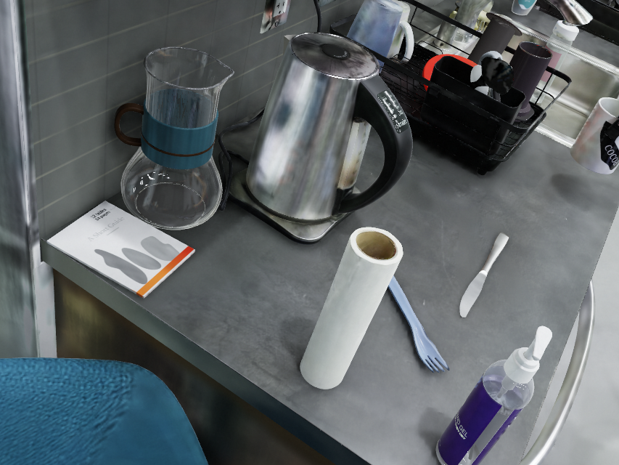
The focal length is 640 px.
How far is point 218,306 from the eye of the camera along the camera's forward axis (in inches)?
30.45

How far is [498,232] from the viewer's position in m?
1.015

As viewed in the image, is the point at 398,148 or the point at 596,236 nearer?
the point at 398,148

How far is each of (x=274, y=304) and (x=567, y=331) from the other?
0.412 meters

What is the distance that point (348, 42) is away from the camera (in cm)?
84.5

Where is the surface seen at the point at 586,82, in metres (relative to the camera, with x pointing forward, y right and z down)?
(1.704, 0.745, -0.403)

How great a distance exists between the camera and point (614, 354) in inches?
84.22

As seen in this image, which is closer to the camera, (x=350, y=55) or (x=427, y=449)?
(x=427, y=449)

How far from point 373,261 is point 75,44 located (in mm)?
384

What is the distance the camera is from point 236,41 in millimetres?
941

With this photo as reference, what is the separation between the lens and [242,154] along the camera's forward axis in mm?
1012

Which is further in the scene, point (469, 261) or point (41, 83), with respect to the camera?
point (469, 261)

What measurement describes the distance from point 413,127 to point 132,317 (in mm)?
620

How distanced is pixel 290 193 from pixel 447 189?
330 mm

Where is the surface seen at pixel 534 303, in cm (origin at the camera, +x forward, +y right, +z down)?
(90.8, 32.2, 10.1)

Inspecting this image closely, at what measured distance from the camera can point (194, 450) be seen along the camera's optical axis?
823mm

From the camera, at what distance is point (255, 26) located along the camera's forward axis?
0.965 meters
